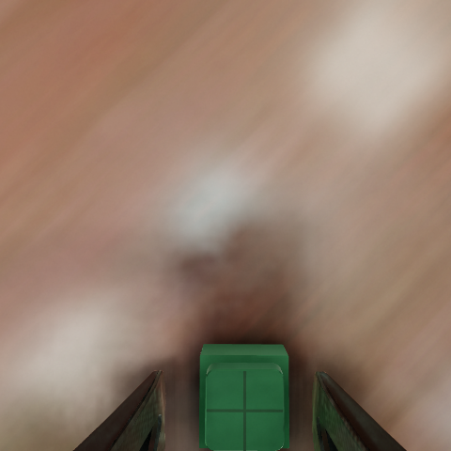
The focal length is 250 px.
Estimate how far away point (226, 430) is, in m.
0.082
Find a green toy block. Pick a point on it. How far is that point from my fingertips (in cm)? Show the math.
Where the fingertips would meet: pixel (236, 388), depth ~ 8.5 cm
Green toy block: pixel (250, 421), depth ~ 8.2 cm
Forward = object depth - fingertip depth = 8.2 - 8.5 = -0.3 cm
Right of the fingertips ~ 0.4 cm
Down from the fingertips ~ 0.9 cm
Distance = sqrt(forward**2 + right**2 + down**2) = sqrt((-0.3)**2 + 0.4**2 + 0.9**2) = 1.0 cm
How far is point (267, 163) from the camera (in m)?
0.101
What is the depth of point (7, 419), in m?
0.095
